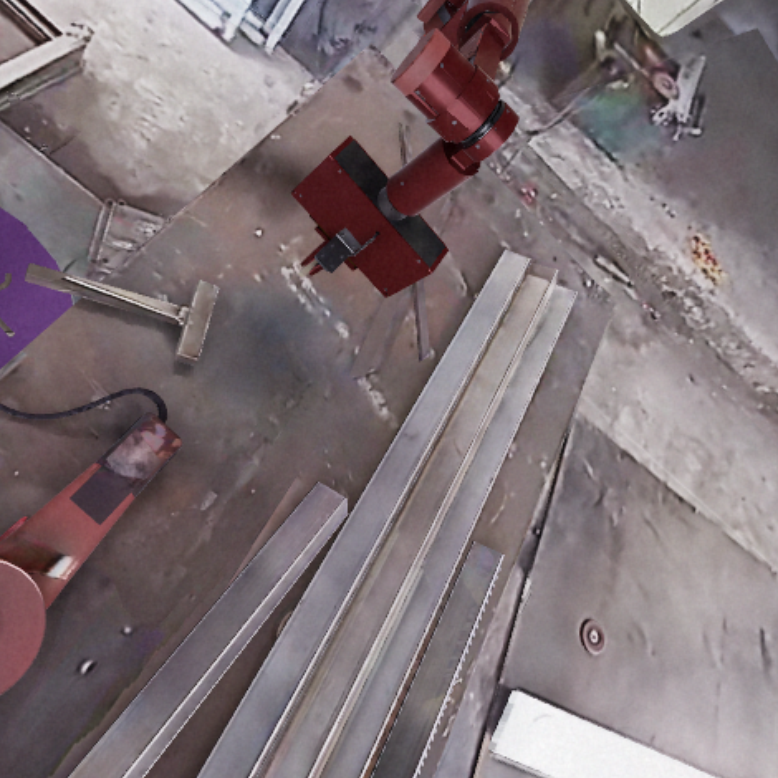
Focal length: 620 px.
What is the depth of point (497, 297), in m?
0.982
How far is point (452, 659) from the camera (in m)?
0.727
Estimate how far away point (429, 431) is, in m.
0.824
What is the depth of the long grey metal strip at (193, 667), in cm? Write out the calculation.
Real size ≈ 5.2 cm
Endpoints: (173, 650), (214, 685)
Apparent size = √((214 − 173)² + (685 − 650)²) = 54 px
Depth = focal length × real size / apparent size = 620 × 5.2 / 54 = 59.7 cm
